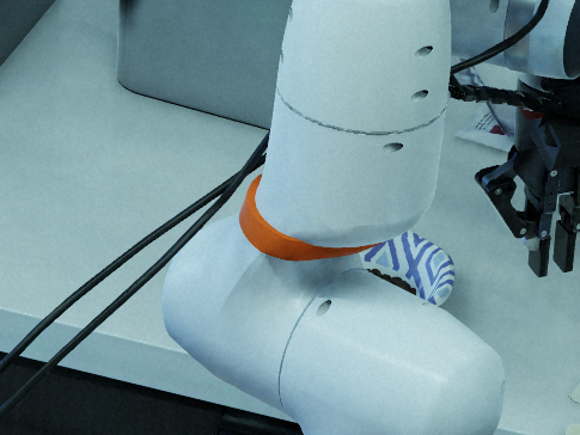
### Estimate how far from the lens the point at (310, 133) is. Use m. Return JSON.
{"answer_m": 2.61}

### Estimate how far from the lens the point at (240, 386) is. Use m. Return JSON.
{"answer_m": 2.75}

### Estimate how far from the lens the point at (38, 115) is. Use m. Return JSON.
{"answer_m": 3.51}

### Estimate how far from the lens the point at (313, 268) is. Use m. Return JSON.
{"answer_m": 2.71}

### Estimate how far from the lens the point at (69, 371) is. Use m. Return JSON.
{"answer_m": 3.28}

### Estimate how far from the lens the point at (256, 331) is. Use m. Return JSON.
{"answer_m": 2.71}

